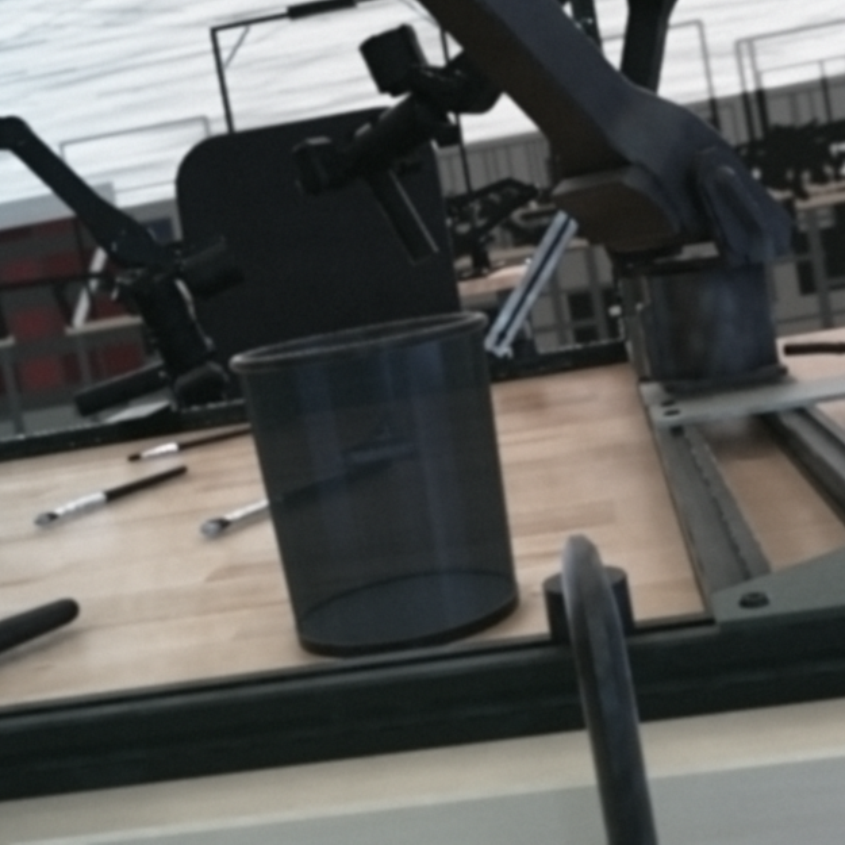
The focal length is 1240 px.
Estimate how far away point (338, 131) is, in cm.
213.1
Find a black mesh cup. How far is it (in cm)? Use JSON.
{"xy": [341, 417], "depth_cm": 37.8}
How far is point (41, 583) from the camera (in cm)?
58.3
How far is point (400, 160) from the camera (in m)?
1.412
